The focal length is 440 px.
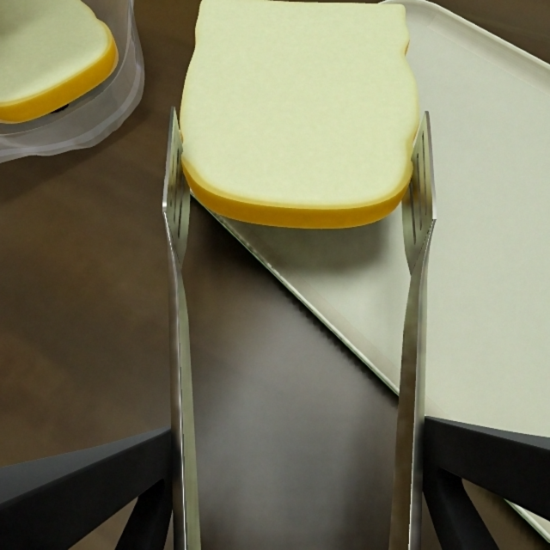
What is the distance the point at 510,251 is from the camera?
8.69 inches

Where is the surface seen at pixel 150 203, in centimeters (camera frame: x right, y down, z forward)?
(-6.9, -4.0, 24.4)

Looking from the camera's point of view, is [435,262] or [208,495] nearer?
[208,495]

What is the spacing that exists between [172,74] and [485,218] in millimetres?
218

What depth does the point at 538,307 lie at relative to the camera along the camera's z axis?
206 mm

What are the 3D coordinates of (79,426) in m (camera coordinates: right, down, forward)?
(-0.085, 0.066, 0.190)

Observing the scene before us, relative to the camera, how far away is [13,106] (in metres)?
0.26

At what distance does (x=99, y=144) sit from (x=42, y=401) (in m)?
0.15

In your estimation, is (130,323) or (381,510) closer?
(381,510)

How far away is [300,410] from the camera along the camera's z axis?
0.625 ft

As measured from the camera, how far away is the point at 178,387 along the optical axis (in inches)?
4.11

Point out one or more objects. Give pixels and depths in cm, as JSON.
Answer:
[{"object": "white bread slice", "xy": [298, 97], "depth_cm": 19.9}, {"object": "clear plastic film", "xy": [100, 126], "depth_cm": 26.4}]

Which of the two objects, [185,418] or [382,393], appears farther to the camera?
[382,393]

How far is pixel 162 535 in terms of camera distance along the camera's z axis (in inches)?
3.86

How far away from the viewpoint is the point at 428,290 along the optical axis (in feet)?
0.69

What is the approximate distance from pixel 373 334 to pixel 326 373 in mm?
28

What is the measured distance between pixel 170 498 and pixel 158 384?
9.6 centimetres

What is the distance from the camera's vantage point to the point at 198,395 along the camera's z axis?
0.638 feet
